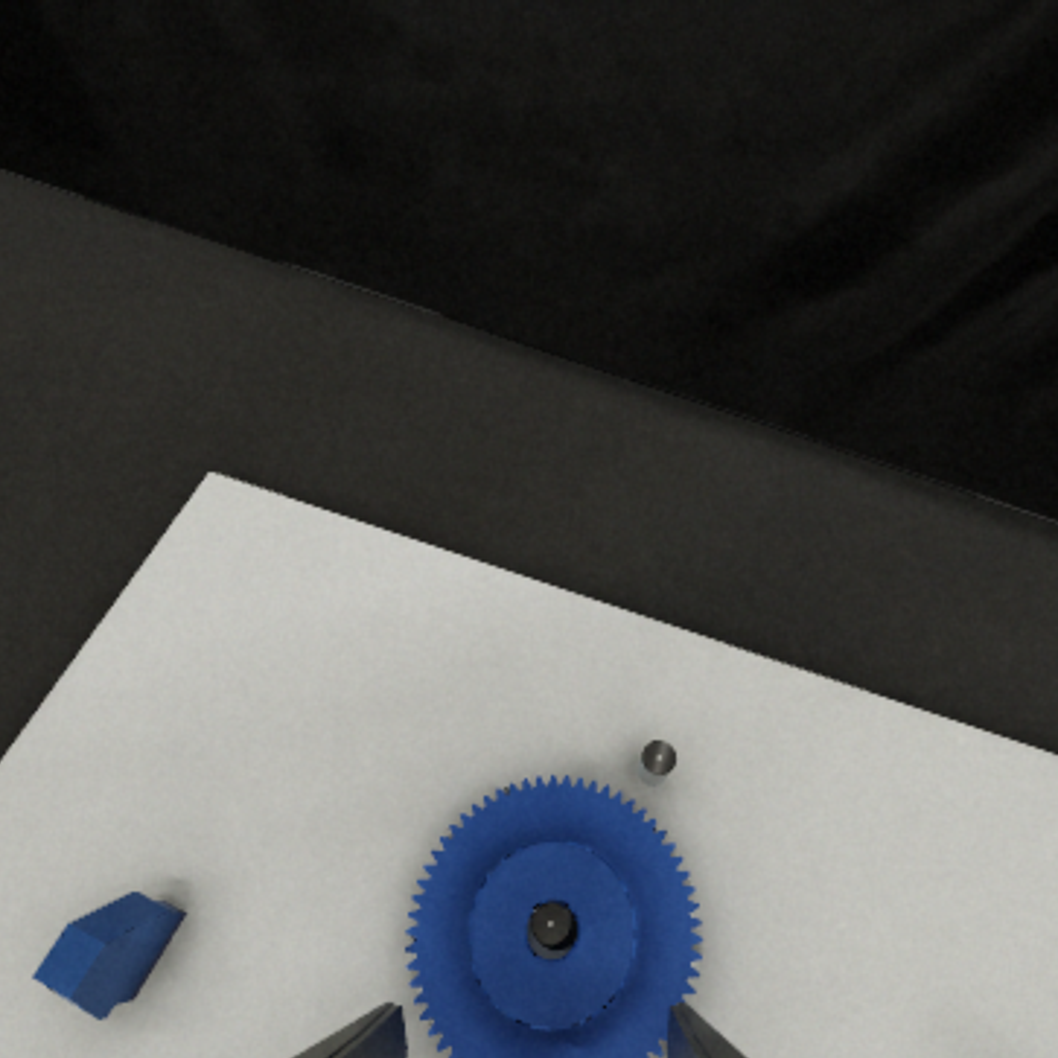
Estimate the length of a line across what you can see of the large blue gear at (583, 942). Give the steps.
True size ≈ 6.0 cm
Edge pixels: (414, 942), (699, 942)
Apparent size = 699 − 414 = 285 px
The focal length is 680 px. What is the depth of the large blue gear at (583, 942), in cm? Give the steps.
Depth = focal length × true size / apparent size = 680 × 6.0 / 285 = 14.3 cm
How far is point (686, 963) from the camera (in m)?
0.141
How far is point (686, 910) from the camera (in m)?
0.145
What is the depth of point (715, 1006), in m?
0.146
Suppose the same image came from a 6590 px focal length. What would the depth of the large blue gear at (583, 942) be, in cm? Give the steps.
Depth = focal length × true size / apparent size = 6590 × 6.0 / 285 = 138.7 cm
